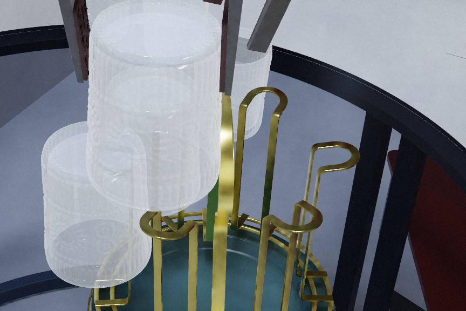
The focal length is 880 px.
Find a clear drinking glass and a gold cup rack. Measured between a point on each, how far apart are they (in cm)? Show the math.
Clear drinking glass: at (149, 50), depth ≈ 44.7 cm
Gold cup rack: at (190, 249), depth ≈ 57.8 cm
Gap across the image ≈ 11.7 cm
Depth gap = 57.8 − 44.7 = 13.1 cm
Total distance = √(gap across the image² + depth gap²) = √(11.7² + 13.1²) = 17.6 cm
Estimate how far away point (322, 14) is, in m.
2.076
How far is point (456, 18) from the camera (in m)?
2.085
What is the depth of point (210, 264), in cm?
74.8
